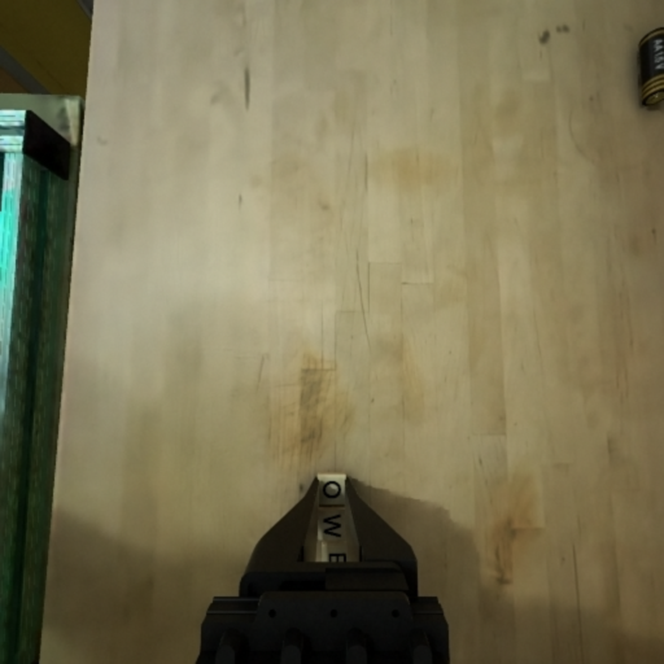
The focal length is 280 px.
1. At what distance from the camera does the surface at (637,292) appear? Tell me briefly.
The surface at (637,292) sits about 201 mm away.
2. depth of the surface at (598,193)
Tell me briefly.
207 mm.
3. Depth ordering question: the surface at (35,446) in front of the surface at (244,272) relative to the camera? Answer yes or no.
no
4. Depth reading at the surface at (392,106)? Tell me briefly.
About 210 mm from the camera.
